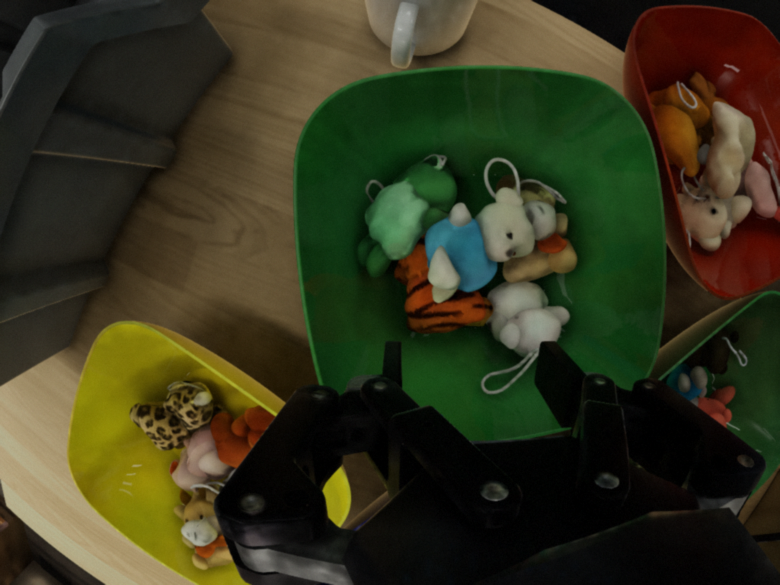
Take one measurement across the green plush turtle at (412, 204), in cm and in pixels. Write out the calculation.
Actual size ≈ 7.7 cm
Opposite edges: (358, 259), (448, 169)
Apparent size = √((448 - 358)² + (259 - 169)²) = 127 px
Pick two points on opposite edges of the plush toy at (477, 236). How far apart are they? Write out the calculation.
Actual size ≈ 4.0 cm
Opposite edges: (450, 211), (505, 261)
Apparent size = √((505 - 450)² + (261 - 211)²) = 74 px
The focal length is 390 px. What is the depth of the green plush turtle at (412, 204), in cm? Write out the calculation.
Depth = focal length · actual size / apparent size = 390 · 7.7 / 127 = 23.6 cm
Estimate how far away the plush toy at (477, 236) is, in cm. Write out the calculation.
Depth = focal length · actual size / apparent size = 390 · 4.0 / 74 = 21.1 cm
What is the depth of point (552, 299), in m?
0.258
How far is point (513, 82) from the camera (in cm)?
17.9
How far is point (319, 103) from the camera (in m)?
0.251
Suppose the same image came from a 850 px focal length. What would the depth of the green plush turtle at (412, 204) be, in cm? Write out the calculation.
Depth = focal length · actual size / apparent size = 850 · 7.7 / 127 = 51.5 cm
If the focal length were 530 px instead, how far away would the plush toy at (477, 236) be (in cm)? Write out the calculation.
Depth = focal length · actual size / apparent size = 530 · 4.0 / 74 = 28.6 cm
